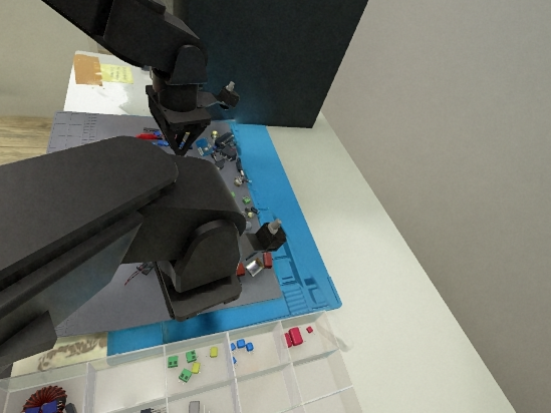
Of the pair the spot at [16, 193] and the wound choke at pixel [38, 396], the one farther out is the wound choke at pixel [38, 396].
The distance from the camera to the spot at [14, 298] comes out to 0.101m.
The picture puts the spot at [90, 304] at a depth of 0.350m.
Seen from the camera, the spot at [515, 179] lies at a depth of 1.132m.
